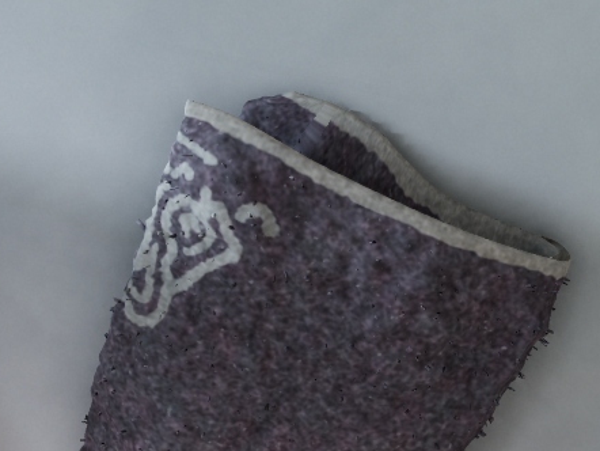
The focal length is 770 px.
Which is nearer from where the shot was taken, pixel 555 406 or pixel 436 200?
pixel 436 200

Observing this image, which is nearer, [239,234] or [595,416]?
[239,234]

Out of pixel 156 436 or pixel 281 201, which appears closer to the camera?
pixel 281 201

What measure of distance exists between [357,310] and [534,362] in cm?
9.7

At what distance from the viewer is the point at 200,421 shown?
303 mm

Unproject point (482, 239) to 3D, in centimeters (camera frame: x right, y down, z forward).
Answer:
(6.7, 0.5, 27.8)

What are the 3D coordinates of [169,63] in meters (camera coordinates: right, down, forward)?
(-0.051, -0.063, 0.312)

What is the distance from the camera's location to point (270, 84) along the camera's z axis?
1.016 ft

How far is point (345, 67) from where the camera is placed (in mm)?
304

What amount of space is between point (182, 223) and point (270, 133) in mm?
54

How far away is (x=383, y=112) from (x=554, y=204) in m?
0.080

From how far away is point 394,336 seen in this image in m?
0.286

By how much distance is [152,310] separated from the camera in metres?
0.297

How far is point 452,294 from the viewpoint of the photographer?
28.2 centimetres

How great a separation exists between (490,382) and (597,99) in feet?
0.391

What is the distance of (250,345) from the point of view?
0.294 metres

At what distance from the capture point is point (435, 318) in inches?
11.18
